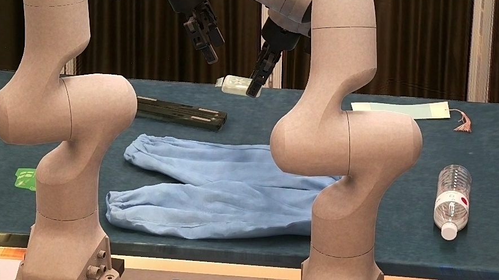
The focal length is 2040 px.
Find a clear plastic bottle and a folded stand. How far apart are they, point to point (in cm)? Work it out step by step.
Clear plastic bottle: at (454, 212), depth ≈ 383.6 cm
Folded stand: at (179, 110), depth ≈ 429.1 cm
Difference in the image plane ≈ 56.4 cm
Depth difference = 429.1 − 383.6 = 45.5 cm
Straight-line distance = √(difference in the image plane² + depth difference²) = √(56.4² + 45.5²) = 72.5 cm
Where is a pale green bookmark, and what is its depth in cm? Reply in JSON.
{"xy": [425, 110], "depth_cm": 433.2}
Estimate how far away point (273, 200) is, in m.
3.935
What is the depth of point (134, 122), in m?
4.276
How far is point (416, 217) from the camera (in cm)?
392.7
